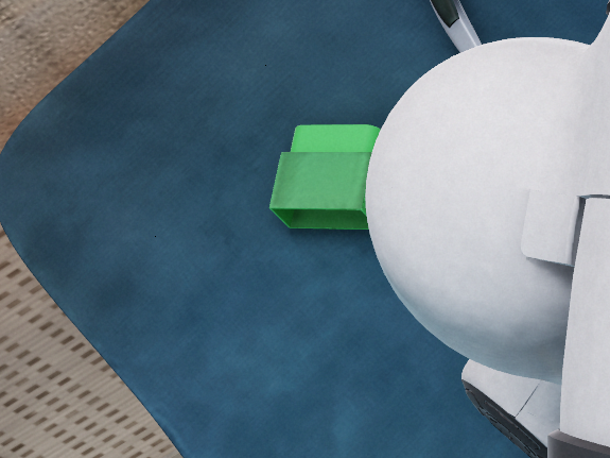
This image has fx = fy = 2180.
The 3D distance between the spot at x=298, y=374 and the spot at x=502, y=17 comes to 0.25 meters.
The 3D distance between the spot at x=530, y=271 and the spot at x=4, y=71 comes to 1.02 meters.
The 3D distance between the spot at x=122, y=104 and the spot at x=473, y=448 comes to 0.35 meters.
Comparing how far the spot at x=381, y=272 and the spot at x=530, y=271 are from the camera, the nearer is the spot at x=530, y=271.
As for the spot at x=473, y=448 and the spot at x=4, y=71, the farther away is the spot at x=4, y=71.
